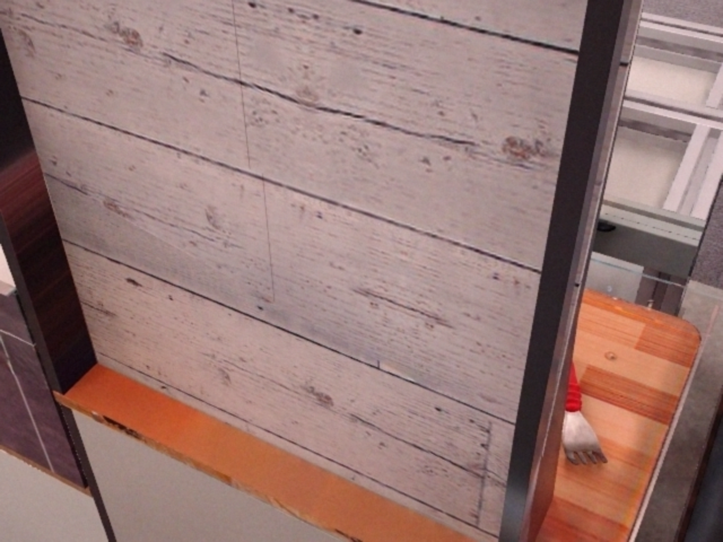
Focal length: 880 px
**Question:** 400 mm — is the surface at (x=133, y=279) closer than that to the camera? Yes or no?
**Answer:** no

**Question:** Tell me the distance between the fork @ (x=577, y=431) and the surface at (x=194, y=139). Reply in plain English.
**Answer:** I'd say 326 mm.

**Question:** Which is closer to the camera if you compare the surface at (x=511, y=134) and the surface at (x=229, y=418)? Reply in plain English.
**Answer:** Going with the surface at (x=511, y=134).

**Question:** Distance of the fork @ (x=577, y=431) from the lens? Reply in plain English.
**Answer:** Roughly 595 mm.

